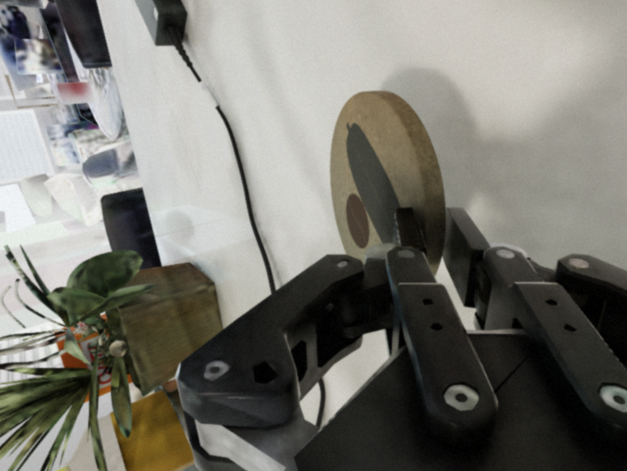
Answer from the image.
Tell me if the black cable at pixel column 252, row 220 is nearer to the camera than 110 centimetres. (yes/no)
yes
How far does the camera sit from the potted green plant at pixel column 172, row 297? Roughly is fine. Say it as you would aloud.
sixty-one centimetres
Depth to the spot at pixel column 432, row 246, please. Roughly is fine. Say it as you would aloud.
sixteen centimetres
